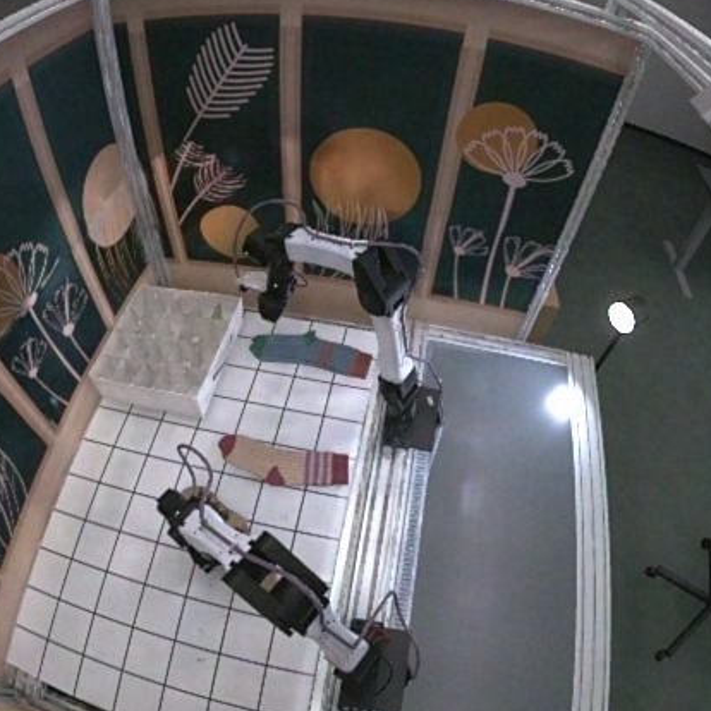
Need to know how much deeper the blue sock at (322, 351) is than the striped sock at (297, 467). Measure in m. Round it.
0.21 m
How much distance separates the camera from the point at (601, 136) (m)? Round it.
0.86 m
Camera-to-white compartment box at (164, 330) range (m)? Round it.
1.29 m
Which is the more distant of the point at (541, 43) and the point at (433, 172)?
the point at (433, 172)
